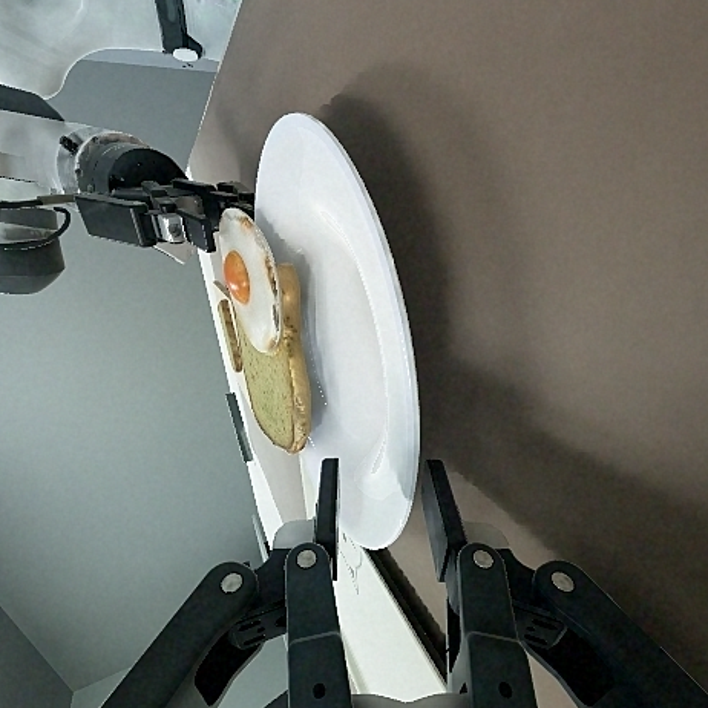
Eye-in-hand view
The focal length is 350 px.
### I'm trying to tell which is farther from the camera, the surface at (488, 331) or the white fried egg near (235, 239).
white fried egg near (235, 239)

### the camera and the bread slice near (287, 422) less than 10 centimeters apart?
No

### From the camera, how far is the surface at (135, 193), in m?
0.297

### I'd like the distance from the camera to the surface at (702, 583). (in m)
0.070

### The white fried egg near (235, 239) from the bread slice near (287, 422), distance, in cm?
13.4

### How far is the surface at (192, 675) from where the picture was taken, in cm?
6.5

